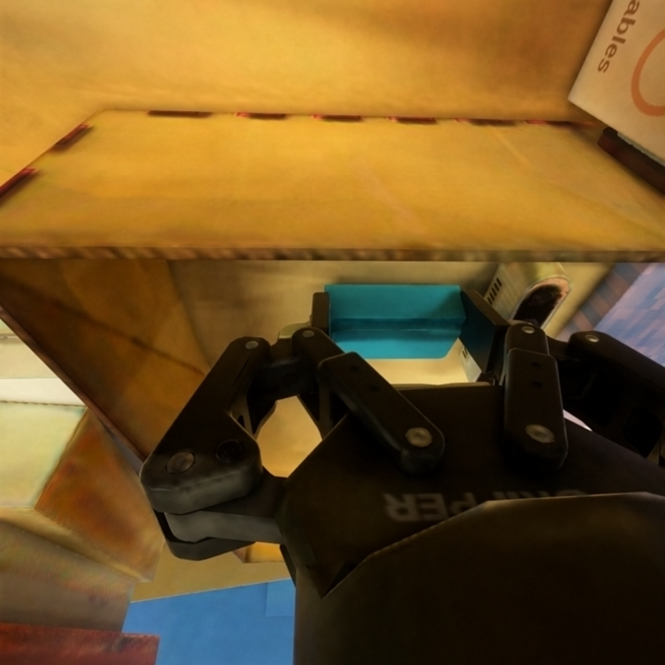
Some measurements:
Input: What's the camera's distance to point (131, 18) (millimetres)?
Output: That's 100mm.
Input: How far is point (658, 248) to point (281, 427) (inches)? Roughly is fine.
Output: Around 10in.
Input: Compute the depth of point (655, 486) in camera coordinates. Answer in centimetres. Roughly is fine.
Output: I'd say 7cm.
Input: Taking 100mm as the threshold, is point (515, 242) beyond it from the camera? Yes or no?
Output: No
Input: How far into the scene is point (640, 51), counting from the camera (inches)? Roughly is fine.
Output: Maybe 4in.
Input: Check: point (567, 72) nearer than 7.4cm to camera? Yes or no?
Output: No
